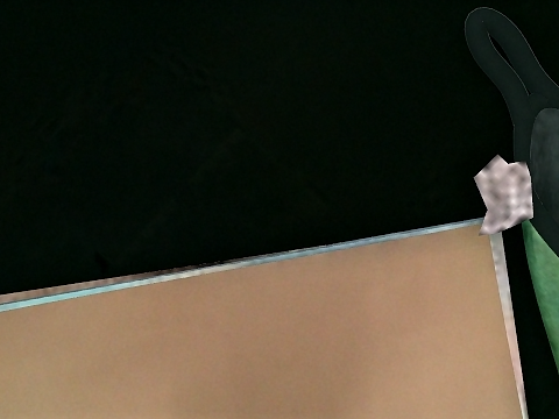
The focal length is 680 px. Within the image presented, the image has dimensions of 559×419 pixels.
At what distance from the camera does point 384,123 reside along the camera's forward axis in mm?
245

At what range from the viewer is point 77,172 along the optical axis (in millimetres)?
251

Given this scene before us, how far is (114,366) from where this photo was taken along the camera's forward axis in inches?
9.72

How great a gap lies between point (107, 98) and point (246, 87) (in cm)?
5.0

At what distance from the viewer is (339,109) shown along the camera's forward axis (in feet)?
0.806

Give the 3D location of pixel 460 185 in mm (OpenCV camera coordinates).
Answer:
(66, -9, 246)

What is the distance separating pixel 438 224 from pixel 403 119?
0.040 m

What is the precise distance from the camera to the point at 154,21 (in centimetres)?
24.6

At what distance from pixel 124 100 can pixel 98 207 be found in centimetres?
4.0

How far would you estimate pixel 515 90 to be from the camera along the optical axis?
0.237 metres

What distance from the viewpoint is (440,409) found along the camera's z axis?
24.4cm

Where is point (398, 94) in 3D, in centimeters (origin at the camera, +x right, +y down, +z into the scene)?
(4.3, -4.1, 24.4)

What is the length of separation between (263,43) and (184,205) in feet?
0.213

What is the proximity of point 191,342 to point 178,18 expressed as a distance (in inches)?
4.57

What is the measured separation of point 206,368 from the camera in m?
0.246

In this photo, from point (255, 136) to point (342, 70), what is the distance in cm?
3.9

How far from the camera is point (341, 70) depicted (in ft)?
0.802

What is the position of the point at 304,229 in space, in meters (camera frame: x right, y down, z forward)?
(0.009, 0.007, 0.249)
